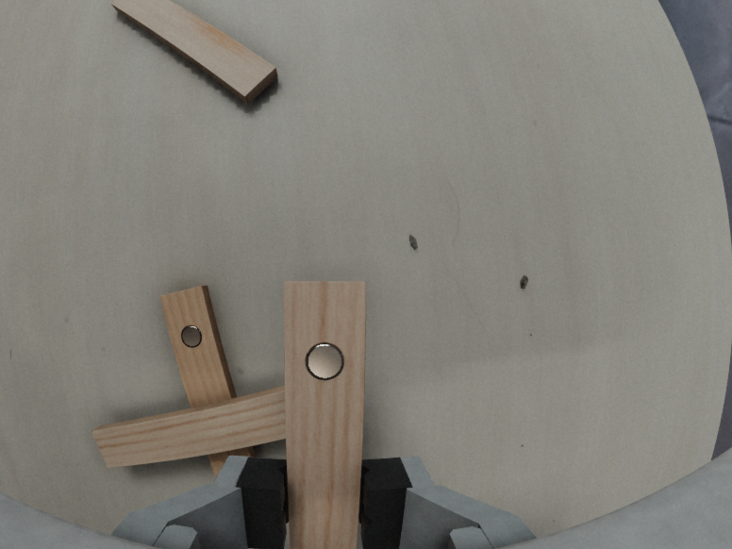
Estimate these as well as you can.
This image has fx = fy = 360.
[INFO] depth to the spot at x=574, y=407 (inches): 5.7
[INFO] depth offset the spot at x=683, y=318 relative to the spot at x=394, y=408 (inches): 0.8
[INFO] depth at the spot at x=546, y=368 (inches): 5.6
[INFO] estimated depth of the plain wooden stick at x=168, y=23 (inches): 4.6
[INFO] distance from camera to the spot at x=290, y=13 (inches): 5.1
[INFO] viewer distance to the spot at x=625, y=286 (inches): 5.8
[INFO] estimated depth of the spot at x=418, y=356 (inches): 5.3
